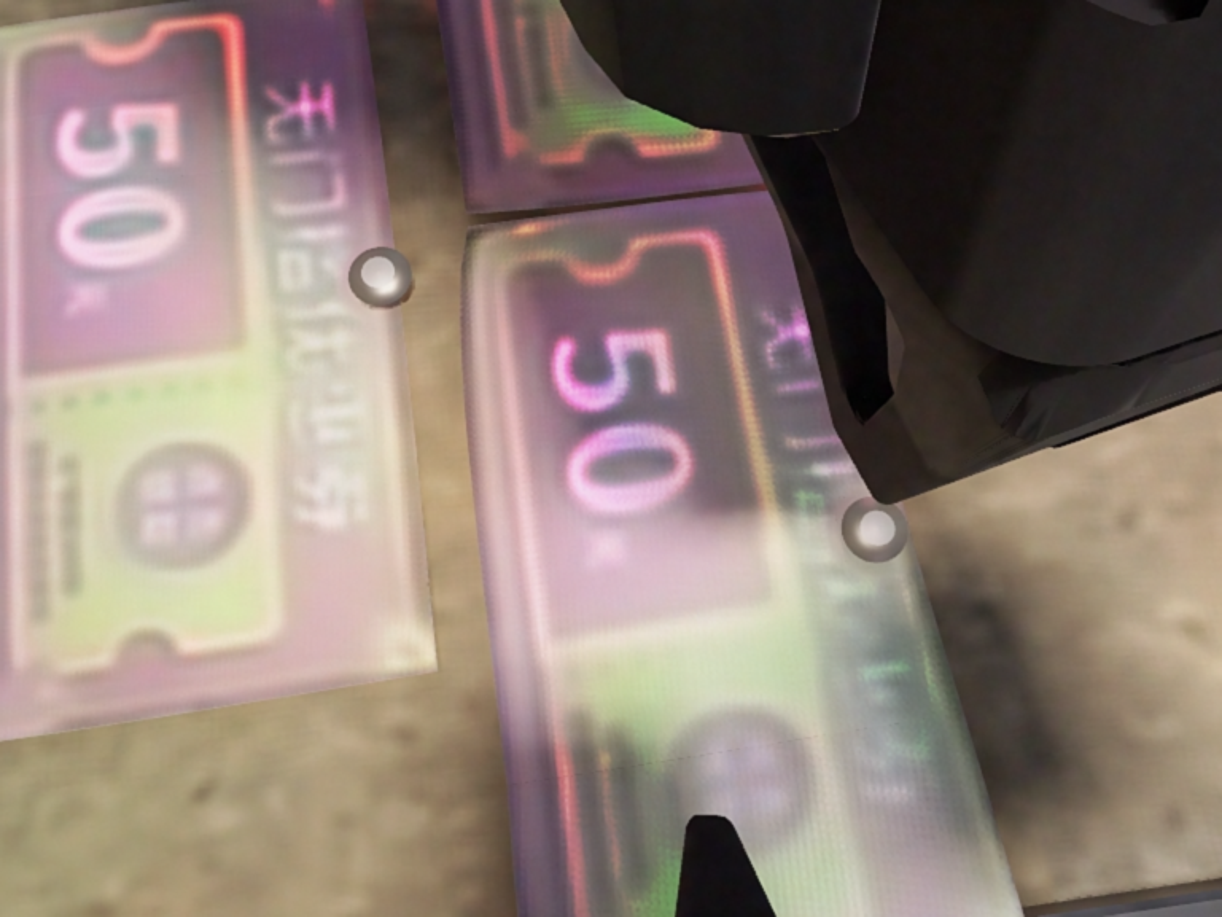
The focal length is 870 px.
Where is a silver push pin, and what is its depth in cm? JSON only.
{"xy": [393, 271], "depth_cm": 14.6}
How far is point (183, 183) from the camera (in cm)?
15.1
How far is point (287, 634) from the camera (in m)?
0.13
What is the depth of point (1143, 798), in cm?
13.4
